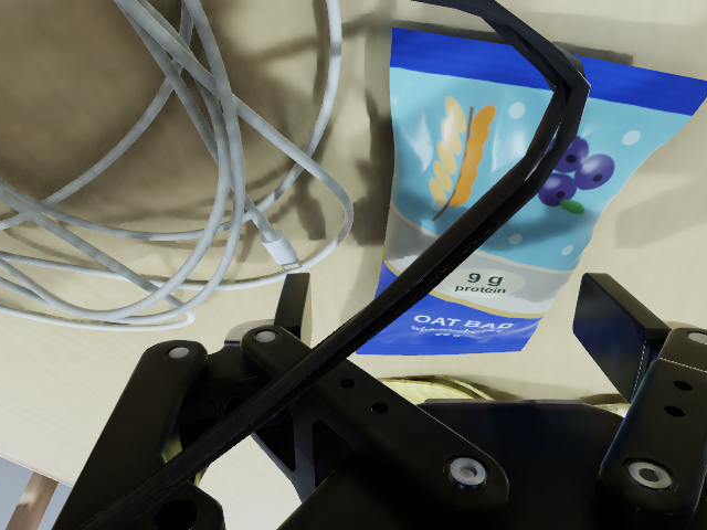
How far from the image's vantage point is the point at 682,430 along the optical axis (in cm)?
8.2

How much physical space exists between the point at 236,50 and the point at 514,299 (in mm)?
116

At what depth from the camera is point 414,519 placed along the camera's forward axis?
7.3 cm

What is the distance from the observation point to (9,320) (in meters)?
0.23

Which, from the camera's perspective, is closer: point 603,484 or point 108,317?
point 603,484

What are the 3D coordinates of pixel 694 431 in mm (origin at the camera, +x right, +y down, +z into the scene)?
(54, 26, 81)

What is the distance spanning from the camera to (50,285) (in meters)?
0.21

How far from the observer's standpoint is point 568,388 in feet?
0.90

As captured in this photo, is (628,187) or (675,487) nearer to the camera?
(675,487)

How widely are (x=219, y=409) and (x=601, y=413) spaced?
0.254ft

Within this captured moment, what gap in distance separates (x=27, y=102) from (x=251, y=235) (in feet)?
0.26

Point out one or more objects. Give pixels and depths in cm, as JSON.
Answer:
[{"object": "white charging cable", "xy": [136, 13], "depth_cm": 9.7}]

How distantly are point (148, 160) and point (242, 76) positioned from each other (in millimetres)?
44

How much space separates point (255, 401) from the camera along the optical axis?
61 millimetres

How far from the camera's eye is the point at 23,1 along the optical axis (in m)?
0.12

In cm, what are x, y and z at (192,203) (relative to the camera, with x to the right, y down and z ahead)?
(-5.5, -2.1, 16.9)

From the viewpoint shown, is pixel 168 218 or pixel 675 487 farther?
pixel 168 218

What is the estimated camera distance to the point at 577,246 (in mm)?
154
